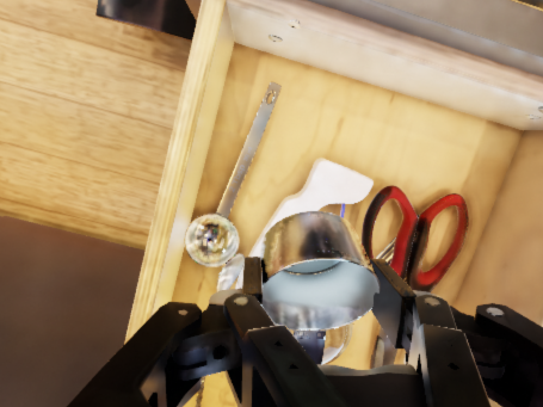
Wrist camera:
<question>Less than 2 inches between the lens and pixel (437, 335)? (yes/no)</question>
<answer>No.</answer>
<question>I need to know: is pixel (128, 4) over 12 inches from the camera? (yes/no)</question>
<answer>Yes.</answer>
<question>what depth is pixel (65, 388) at</question>
<answer>Approx. 16.0 inches.</answer>
